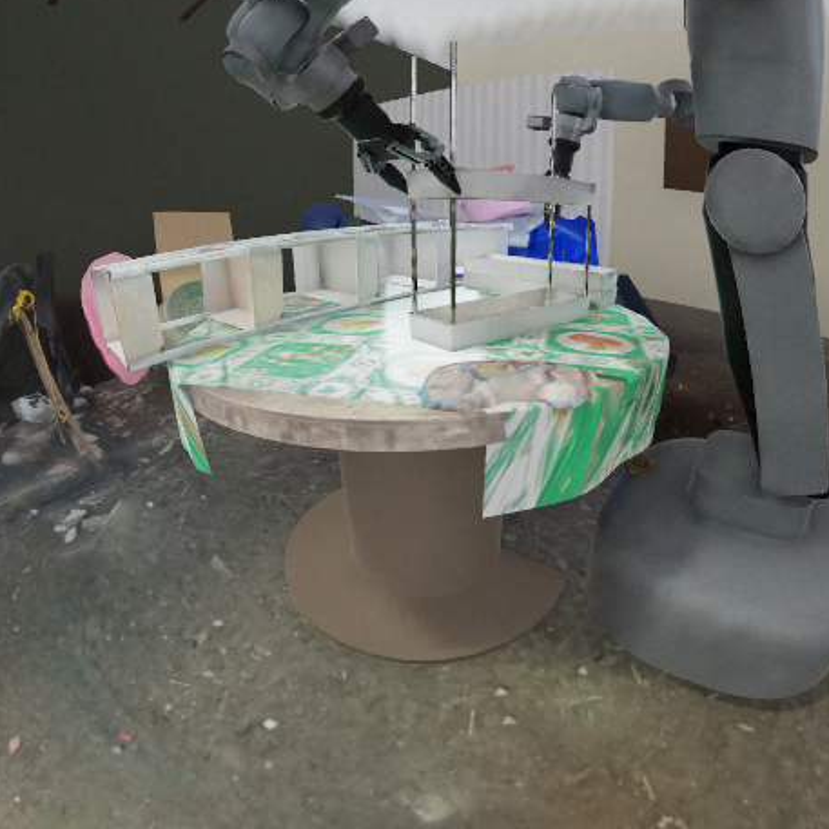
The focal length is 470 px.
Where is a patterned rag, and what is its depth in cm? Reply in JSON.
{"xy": [477, 376], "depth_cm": 49.6}
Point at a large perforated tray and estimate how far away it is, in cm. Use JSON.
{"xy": [566, 193], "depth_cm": 68.9}
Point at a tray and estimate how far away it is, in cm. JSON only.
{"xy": [510, 265], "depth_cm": 96.6}
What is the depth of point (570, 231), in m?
1.687
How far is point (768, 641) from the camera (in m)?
0.497
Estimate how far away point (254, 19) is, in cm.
32.4
